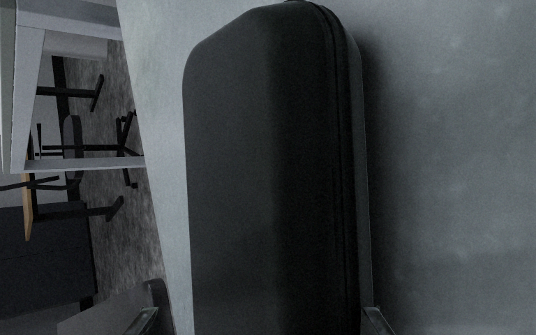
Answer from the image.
Please estimate how far pixel 163,255 lies ahead of the gripper tips along its pointing axis. (Unit: cm)
~23.6 centimetres

Where's pixel 165,126 relative to you, gripper frame, all three ways? (Unit: cm)
10.4 centimetres to the left, then 9.3 centimetres up, then 22.3 centimetres forward

Ignoring left-right and up-down, how far ahead of the fingers along the gripper's axis is pixel 368,150? (Unit: cm)
~1.5 centimetres

To center pixel 368,150 on the gripper's axis, what sideways and vertical motion is required? (Unit: cm)
5.2 centimetres to the right, then 7.5 centimetres up

Checking alignment with pixel 163,255: does the arm go left or right?
left

